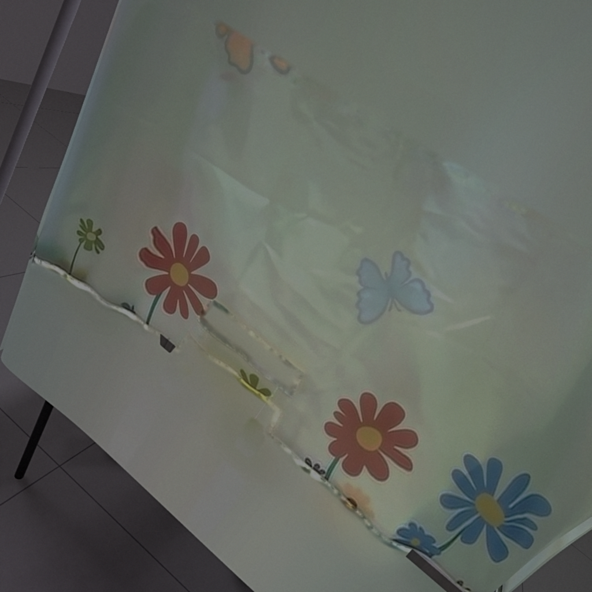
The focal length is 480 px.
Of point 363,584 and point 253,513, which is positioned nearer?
point 363,584

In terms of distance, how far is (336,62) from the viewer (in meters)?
0.65

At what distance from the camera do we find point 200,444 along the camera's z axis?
910 millimetres

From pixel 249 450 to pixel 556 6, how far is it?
0.79 m

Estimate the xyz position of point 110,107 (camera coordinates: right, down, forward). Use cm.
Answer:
(-30.9, -31.4, 79.4)

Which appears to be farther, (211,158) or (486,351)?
(211,158)

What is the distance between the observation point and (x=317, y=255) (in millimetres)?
724

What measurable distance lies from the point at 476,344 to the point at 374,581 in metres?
0.47

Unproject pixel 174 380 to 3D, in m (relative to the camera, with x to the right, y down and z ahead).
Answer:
(-0.230, 0.160, 0.899)

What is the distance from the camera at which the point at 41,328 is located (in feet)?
3.24

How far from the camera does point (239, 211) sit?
756mm

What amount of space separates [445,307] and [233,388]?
1.292ft

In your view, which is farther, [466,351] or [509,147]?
[466,351]

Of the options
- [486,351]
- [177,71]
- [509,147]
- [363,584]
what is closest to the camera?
[509,147]

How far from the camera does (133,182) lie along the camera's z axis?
82.0cm

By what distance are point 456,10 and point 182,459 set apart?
86.8cm

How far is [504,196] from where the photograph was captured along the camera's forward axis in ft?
2.02

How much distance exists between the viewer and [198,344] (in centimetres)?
85.1

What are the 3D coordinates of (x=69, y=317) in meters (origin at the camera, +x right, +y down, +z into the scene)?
(-0.454, 0.042, 0.952)

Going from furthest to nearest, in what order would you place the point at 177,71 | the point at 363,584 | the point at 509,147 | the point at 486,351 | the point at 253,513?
the point at 253,513 > the point at 363,584 > the point at 177,71 > the point at 486,351 > the point at 509,147

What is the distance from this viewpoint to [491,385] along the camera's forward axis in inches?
26.63

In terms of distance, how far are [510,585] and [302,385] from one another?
486 millimetres

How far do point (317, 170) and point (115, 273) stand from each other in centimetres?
43.0
